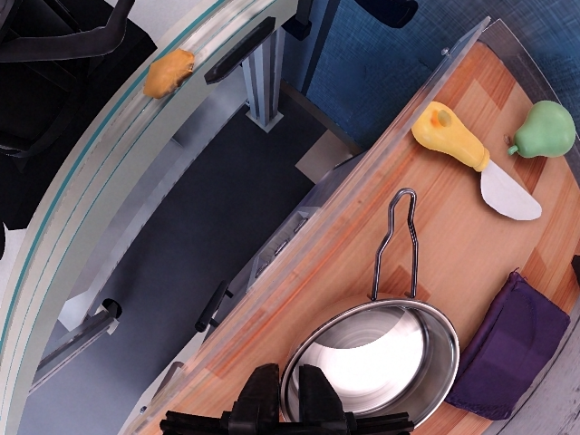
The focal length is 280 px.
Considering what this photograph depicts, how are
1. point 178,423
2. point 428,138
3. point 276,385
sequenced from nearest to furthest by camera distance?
point 178,423, point 276,385, point 428,138

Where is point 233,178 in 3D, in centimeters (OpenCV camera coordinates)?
(-13.3, -9.0, 65.2)

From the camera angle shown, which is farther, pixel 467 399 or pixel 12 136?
pixel 467 399

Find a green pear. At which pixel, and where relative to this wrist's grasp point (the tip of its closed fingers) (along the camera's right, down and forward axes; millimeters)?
(550, 123), offset (166, -143, -10)

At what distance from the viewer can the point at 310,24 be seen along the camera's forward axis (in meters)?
0.19

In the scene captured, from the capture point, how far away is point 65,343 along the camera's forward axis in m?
0.39

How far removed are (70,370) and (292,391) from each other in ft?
3.15

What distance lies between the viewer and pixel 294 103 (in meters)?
0.66

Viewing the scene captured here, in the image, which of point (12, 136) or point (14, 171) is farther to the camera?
point (14, 171)

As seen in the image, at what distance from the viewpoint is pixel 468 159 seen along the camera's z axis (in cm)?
13.6

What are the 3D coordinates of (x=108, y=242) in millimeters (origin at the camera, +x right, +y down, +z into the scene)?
(-308, 42, 413)

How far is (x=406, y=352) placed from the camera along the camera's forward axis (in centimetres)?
14.8

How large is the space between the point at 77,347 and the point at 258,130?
2.046 feet

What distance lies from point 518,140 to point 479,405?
192 millimetres

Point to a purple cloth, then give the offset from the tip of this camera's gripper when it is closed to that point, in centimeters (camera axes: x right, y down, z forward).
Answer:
[488,381], offset (14.2, 3.3, 1.4)

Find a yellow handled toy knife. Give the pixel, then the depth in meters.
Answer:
(504,196), 0.145 meters

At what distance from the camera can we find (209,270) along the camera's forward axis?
2.155 feet

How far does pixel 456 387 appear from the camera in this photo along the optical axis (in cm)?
14.3

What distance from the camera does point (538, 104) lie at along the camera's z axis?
12.7cm

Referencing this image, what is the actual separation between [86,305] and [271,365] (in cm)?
53.0
